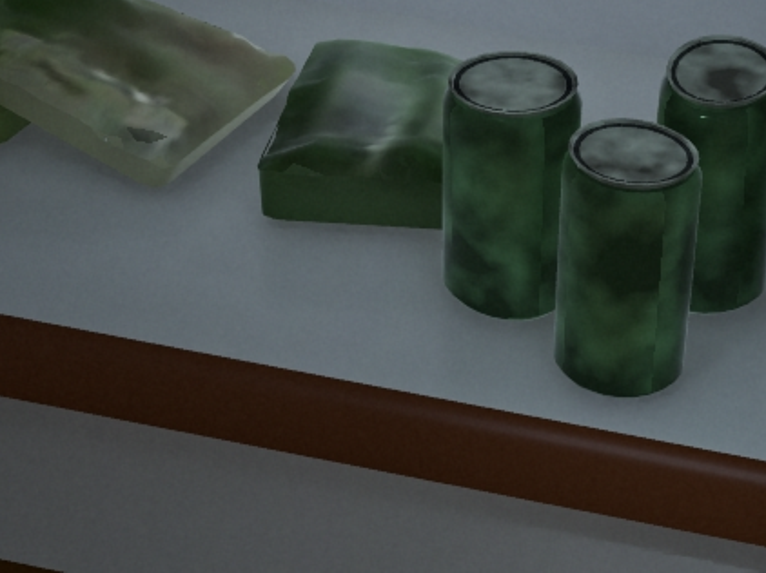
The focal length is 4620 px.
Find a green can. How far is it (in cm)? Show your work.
Pixel: (657, 173)
Opposite edges: (610, 396), (637, 119)
Size in pixels = √((637 - 610)² + (396 - 119)²) = 278 px
Actual size ≈ 12.4 cm
Depth = focal length × actual size / size in pixels = 4620 × 12.4 / 278 = 206.1 cm
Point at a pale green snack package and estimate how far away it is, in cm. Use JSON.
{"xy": [182, 93], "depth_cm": 224.2}
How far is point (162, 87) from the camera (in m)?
2.243
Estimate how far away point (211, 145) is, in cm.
225.6
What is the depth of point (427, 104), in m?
2.218
